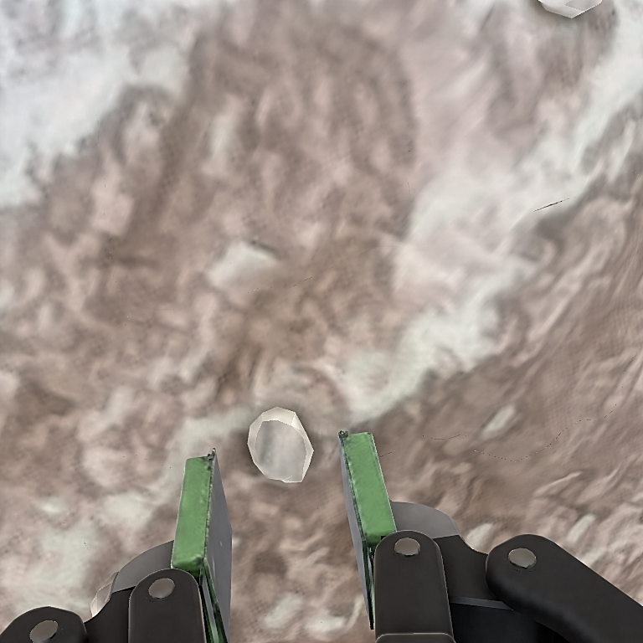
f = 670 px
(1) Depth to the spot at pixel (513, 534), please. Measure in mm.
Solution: Approximately 235 mm.
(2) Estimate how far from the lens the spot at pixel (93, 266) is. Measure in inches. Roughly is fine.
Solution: Approximately 6 in.
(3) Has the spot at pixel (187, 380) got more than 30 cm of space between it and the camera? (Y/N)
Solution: N.
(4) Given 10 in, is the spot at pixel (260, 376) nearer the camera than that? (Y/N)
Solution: Y.
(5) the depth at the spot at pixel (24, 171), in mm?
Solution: Approximately 139 mm.
